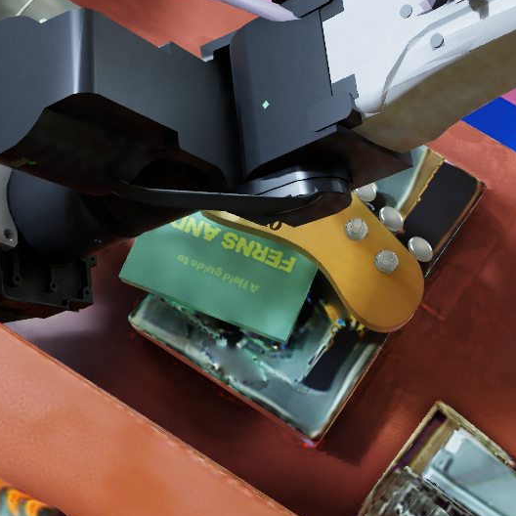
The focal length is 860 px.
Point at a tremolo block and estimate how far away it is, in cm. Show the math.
Location: (481, 483)
Endpoints: (469, 513), (503, 464)
Span in the image = √((503 − 469)² + (513 − 464)²) = 60 px
Real span ≈ 3.5 cm
Distance = focal length × real span / span in the image = 860 × 3.5 / 60 = 50.2 cm
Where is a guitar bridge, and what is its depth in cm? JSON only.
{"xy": [402, 512], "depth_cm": 50.8}
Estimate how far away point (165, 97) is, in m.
0.345
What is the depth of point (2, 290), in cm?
39.9
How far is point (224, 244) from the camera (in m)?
0.518
